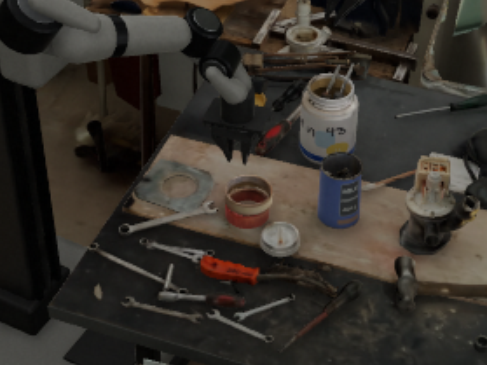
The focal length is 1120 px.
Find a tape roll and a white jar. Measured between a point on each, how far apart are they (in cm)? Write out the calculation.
Tape roll: pixel (259, 210), depth ≈ 193.5 cm
White jar: pixel (325, 131), depth ≈ 203.8 cm
Gap across the image ≈ 18.1 cm
Depth gap = 203.8 − 193.5 = 10.3 cm
Distance = √(gap across the image² + depth gap²) = √(18.1² + 10.3²) = 20.8 cm
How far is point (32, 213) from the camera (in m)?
2.39
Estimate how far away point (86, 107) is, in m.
3.50
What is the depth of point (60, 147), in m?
3.35
